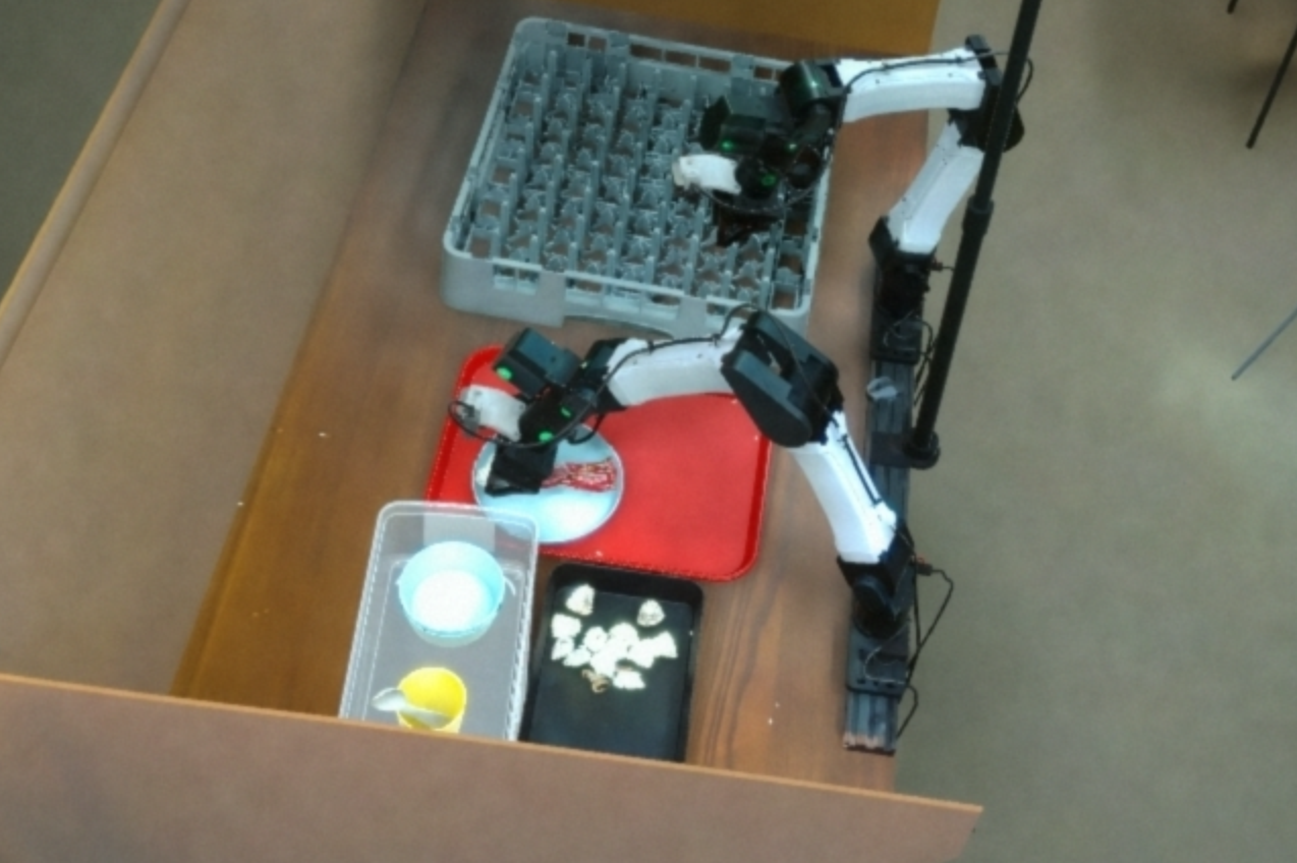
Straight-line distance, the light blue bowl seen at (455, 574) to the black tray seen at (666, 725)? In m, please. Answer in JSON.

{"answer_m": 0.31}

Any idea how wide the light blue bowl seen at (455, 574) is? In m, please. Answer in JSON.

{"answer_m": 0.12}

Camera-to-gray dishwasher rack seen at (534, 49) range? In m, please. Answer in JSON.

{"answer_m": 2.81}

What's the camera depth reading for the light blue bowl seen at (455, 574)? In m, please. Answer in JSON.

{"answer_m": 2.21}

